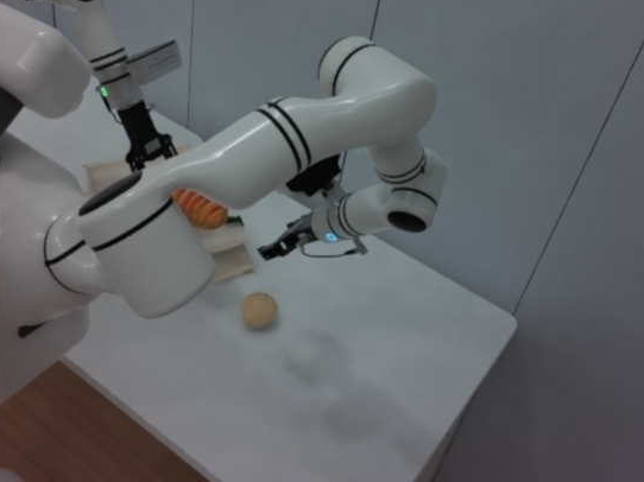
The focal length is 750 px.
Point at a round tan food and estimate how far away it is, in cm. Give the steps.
Location: (254, 304)
Endpoints: (241, 309), (278, 309)
Span in the image = 278 - 241 = 37 px
Actual span ≈ 6.2 cm
Distance from the camera = focal length · actual span / span in the image = 750 · 6.2 / 37 = 125.7 cm
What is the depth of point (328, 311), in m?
1.33
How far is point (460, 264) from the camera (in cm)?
140.3
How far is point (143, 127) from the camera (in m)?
1.21
